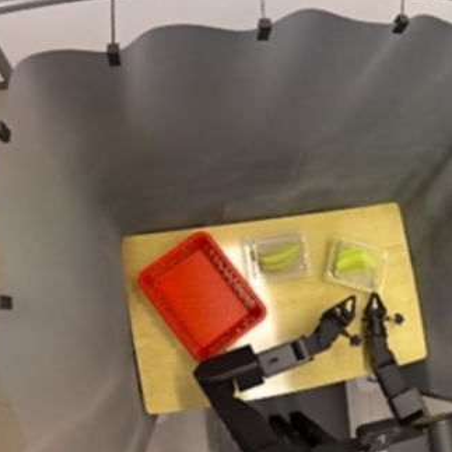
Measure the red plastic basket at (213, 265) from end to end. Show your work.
Real span ≈ 33.9 cm
Opposite edges: (168, 251), (235, 341)
Span in the image = √((235 - 168)² + (341 - 251)²) = 112 px
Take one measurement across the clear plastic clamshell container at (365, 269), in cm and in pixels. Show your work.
Real span ≈ 15.3 cm
Opposite edges: (352, 286), (363, 243)
Span in the image = √((363 - 352)² + (286 - 243)²) = 44 px
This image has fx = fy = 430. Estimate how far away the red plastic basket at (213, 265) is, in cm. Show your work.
Distance from the camera = focal length · real span / span in the image = 430 · 33.9 / 112 = 130.2 cm
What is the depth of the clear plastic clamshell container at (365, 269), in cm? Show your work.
Distance from the camera = focal length · real span / span in the image = 430 · 15.3 / 44 = 149.5 cm
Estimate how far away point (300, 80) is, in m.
0.70
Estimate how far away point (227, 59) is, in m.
0.57
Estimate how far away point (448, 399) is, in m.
1.33
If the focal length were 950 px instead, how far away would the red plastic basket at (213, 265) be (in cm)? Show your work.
Distance from the camera = focal length · real span / span in the image = 950 · 33.9 / 112 = 287.5 cm
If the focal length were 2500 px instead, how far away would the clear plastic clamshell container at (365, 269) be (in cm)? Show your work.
Distance from the camera = focal length · real span / span in the image = 2500 · 15.3 / 44 = 869.3 cm
